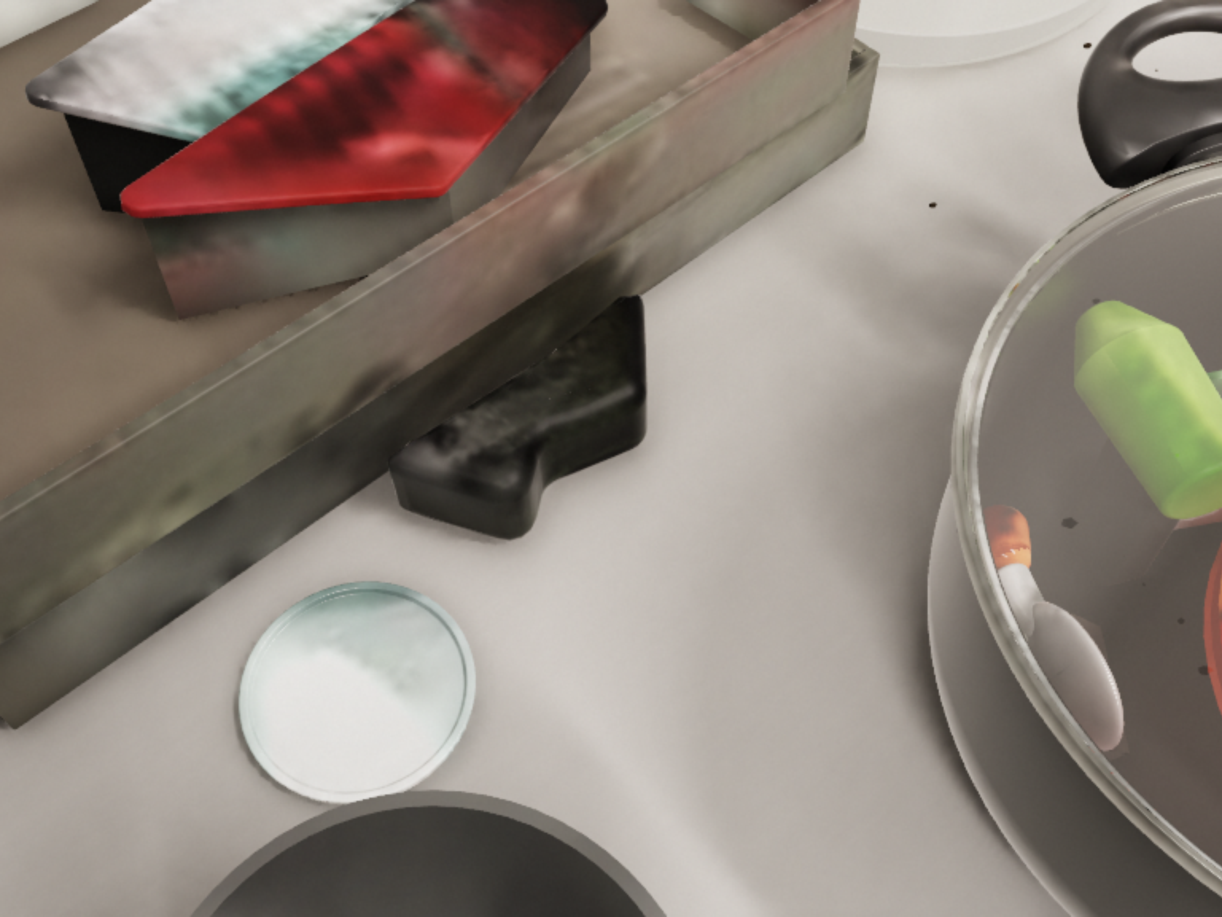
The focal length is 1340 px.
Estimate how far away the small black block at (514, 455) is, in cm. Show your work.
Real size ≈ 9.2 cm
Edge pixels: (425, 517), (645, 365)
Apparent size = √((645 − 425)² + (517 − 365)²) = 267 px
Distance = focal length × real size / apparent size = 1340 × 9.2 / 267 = 46.2 cm
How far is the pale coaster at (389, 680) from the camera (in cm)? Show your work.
Real size ≈ 7.7 cm
Edge pixels: (240, 716), (474, 666)
Apparent size = √((474 − 240)² + (716 − 666)²) = 239 px
Distance = focal length × real size / apparent size = 1340 × 7.7 / 239 = 43.2 cm
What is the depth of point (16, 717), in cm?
43.6
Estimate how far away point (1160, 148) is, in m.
0.409
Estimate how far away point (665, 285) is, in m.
0.526
